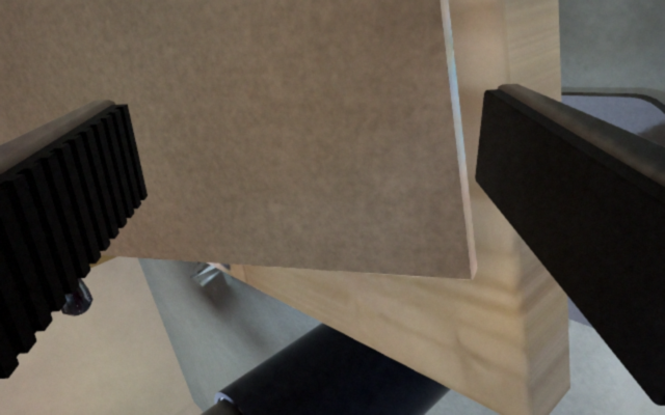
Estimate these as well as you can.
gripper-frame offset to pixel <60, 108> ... left 10.6cm, down 1.8cm, forward 9.4cm
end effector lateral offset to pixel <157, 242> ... left 6.9cm
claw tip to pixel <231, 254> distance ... 9.3cm
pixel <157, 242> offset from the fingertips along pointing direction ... 7.4cm
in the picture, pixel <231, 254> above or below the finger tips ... below
